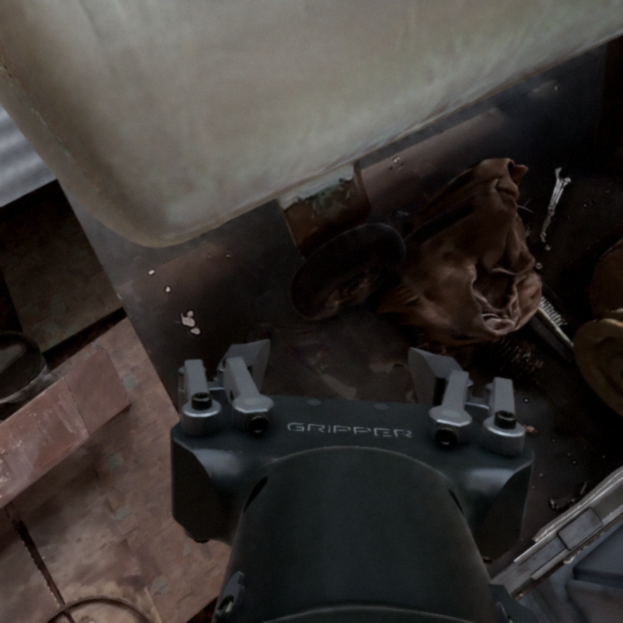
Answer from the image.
**Estimate the distance between the camera and the brown rag at pixel (487,298). Reply in plain English.**
402 mm.

**Looking at this photo, what's the depth of the rusty ribbed tube at pixel (517,356)? Reply in plain English.**
Close to 433 mm.

**Find the depth of point (277,530). Reply in plain English.**
I'd estimate 77 mm.

**please estimate depth for point (335,224)
Reply in plain English.**
Roughly 387 mm.

**I'd like to know which is nearer the camera: point (34,118) or point (427,329). Reply in plain English.**
Looks like point (34,118).

**Which is nearer in depth, point (418,549) or point (620,545)? Reply in plain English.**
The nearer one is point (418,549).

**Measure the straight-line distance from the brown rag at pixel (487,298) to the rusty ribbed tube at pixel (517,356). Reply in plain English.**
Somewhere around 71 mm.

**How far is point (457,16) from me, looking through this camera? Reply in plain English.**
It's 242 mm away.

